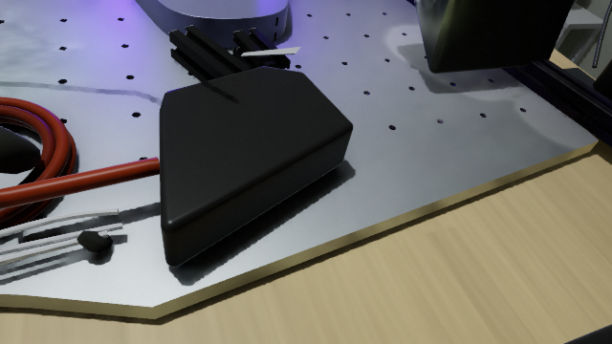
Depth-wise, how much farther is the point at (433,67) than the red cord at (19,200) (m)? Answer: 0.140m.
Which sits closer to the camera, the point at (282,252) or the point at (214,31), in this frame? Answer: The point at (282,252).
How far does the power brick at (246,173) lie from the point of view of this shot (m)? Answer: 0.192m.
So how far is the red cord at (19,200) from the power brick at (246,173) (m)? Answer: 0.093m.
Distance of the point at (132,316) from the lens (m)? Answer: 0.183m.
Is the point at (81,225) farther from the camera than the point at (480,252)? Answer: No.
Determine the distance from the point at (595,111) to the point at (81,225). I need it in m. Answer: 0.347m.
So how far away from us is the point at (595,111) in this picture (m)? Answer: 0.313m.
